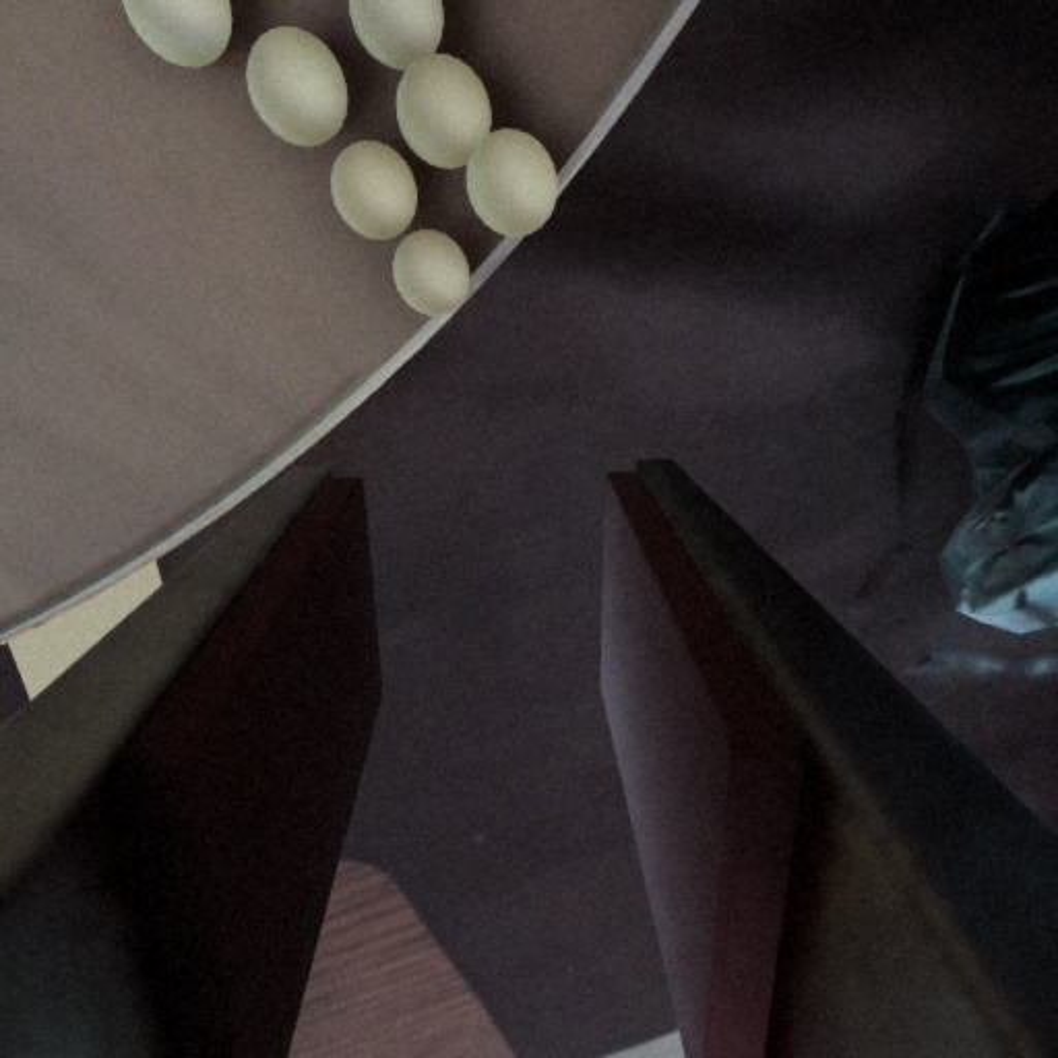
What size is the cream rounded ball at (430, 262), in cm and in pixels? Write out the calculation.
Real span ≈ 1.2 cm
Edge pixels: (430, 229), (430, 316)
Apparent span = 316 − 229 = 87 px
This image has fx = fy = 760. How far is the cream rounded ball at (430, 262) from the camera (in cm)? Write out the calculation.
Depth = focal length × real span ÷ apparent span = 760 × 1.2 ÷ 87 = 10.5 cm
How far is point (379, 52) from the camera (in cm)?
10.2
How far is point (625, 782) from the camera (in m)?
0.062
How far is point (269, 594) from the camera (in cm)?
4.6
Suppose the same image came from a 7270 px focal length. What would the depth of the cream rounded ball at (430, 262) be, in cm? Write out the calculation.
Depth = focal length × real span ÷ apparent span = 7270 × 1.2 ÷ 87 = 100.3 cm
